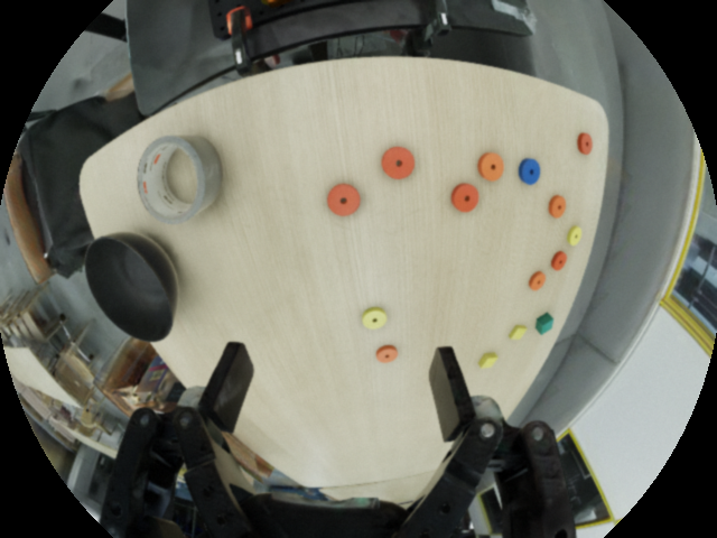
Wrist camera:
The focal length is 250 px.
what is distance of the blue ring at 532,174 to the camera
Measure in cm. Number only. 26.9
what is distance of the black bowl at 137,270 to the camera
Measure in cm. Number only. 28.1
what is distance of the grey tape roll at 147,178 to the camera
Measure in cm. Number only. 19.3
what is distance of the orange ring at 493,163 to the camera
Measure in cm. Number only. 25.9
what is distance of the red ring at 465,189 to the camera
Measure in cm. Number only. 27.5
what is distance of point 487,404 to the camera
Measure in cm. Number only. 7.4
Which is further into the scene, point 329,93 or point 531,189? point 531,189
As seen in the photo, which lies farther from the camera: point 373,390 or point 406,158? point 373,390
